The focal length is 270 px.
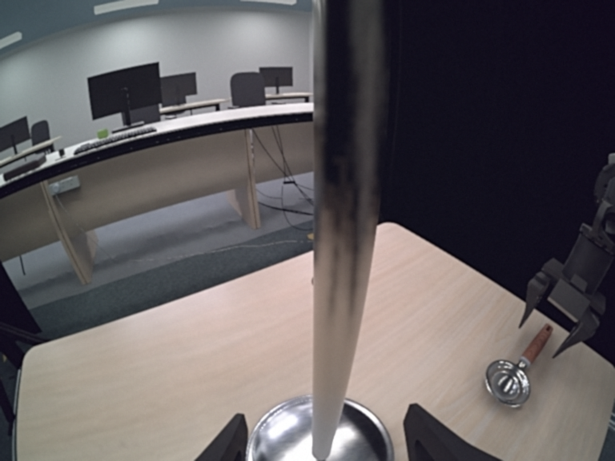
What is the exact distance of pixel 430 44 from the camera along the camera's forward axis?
104.6 centimetres

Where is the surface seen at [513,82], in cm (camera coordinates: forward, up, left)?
(76.9, 60.1, -83.4)

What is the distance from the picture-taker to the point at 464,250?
1.20 metres

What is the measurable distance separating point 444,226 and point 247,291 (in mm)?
1187

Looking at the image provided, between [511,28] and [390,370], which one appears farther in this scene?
[511,28]

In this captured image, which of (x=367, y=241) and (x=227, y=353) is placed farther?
(x=227, y=353)

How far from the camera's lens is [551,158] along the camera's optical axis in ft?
2.42

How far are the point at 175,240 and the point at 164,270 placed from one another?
1.080 feet

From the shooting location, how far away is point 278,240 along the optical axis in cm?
170.2

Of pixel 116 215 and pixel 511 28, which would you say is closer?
pixel 511 28

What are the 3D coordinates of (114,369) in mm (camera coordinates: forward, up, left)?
(270, -187, 261)

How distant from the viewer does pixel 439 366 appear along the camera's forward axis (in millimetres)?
291

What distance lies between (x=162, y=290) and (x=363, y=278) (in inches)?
57.61

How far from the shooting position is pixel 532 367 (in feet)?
0.85

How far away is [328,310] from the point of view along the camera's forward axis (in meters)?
0.08

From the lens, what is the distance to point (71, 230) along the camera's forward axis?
111.0 centimetres

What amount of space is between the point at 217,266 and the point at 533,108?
5.596 feet
